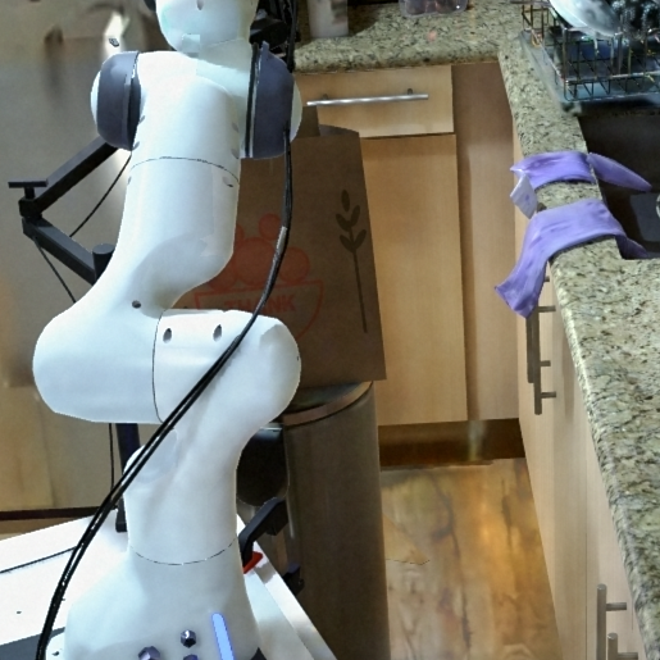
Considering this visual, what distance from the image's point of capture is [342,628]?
2.991m

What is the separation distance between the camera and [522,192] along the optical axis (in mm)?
2799

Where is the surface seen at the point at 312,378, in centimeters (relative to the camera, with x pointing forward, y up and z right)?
(284.2, -6.8, -2.5)

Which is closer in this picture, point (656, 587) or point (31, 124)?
point (656, 587)

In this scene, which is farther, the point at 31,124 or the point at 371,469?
the point at 31,124

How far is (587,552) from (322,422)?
15.87 inches

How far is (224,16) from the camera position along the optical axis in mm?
2119

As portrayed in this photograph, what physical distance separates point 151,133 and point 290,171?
16.3cm

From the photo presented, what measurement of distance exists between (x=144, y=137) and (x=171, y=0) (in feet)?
0.633

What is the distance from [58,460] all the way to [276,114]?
1.685m

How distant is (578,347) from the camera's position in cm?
249.1

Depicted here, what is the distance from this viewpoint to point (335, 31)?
345.0cm

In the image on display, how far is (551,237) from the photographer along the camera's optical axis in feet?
8.998

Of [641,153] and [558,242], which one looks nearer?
[558,242]

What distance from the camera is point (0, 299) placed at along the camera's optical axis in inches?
138.01

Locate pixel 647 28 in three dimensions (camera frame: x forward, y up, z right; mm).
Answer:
(3196, 467, 493)

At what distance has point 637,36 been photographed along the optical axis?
10.549 ft
